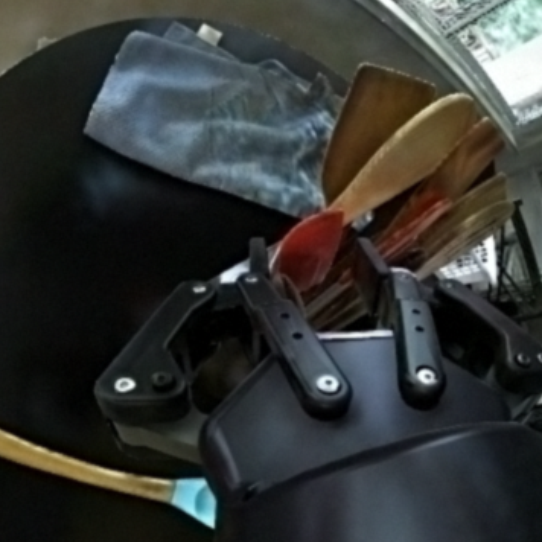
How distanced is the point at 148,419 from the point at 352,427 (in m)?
0.048

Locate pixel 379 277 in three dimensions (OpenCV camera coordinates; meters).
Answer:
(0.043, 0.003, 0.135)

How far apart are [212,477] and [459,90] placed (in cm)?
140.5

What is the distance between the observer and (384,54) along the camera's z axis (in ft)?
2.995

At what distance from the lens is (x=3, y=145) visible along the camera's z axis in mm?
253

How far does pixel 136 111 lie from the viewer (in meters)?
0.322

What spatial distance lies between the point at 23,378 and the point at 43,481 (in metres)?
0.092

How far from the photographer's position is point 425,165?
183 mm

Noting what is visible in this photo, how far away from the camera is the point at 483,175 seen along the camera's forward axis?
22.5 centimetres

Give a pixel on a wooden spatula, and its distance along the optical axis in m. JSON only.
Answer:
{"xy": [443, 121], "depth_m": 0.154}

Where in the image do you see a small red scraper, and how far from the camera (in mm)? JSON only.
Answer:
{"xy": [303, 256], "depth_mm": 190}

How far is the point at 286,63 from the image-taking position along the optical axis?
55.3 cm

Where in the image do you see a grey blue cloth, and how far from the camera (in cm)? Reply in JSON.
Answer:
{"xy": [183, 110], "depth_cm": 37.5}

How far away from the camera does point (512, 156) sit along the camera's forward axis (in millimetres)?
1512

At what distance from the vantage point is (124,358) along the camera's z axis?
0.277 feet

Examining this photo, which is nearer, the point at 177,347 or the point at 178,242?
the point at 177,347

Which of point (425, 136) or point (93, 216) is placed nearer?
point (425, 136)

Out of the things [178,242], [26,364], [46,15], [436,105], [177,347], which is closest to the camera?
[177,347]

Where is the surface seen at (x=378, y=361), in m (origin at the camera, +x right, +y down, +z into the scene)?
(0.030, 0.025, 0.091)

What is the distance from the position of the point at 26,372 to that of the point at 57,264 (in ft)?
0.324
